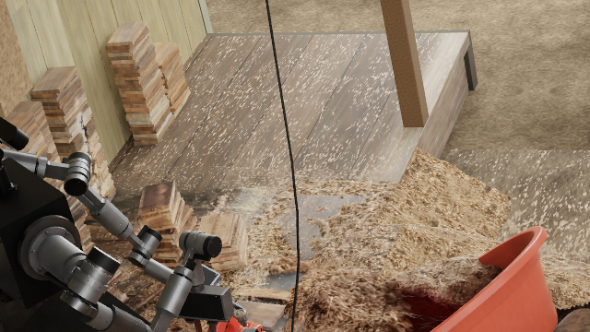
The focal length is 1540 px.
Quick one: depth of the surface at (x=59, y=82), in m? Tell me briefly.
Maybe 4.66 m.

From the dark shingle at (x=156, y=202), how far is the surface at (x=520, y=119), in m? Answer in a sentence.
I get 1.48 m.

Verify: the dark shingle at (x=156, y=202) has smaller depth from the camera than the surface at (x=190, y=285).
No.

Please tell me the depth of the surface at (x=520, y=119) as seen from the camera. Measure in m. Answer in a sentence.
The surface at (x=520, y=119) sits about 5.30 m away.

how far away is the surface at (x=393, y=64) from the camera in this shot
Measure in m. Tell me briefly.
Estimated at 4.84 m.

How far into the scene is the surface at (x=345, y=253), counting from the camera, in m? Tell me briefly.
Close to 4.34 m.

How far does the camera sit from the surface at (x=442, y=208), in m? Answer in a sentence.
Its depth is about 4.66 m.

